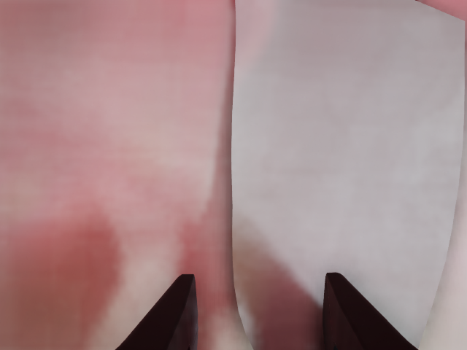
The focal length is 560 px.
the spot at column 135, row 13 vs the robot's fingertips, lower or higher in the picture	higher
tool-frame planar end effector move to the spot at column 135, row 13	4 cm left, 4 cm up
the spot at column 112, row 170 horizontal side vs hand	left
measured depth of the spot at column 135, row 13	16 cm
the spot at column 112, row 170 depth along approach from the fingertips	4 cm
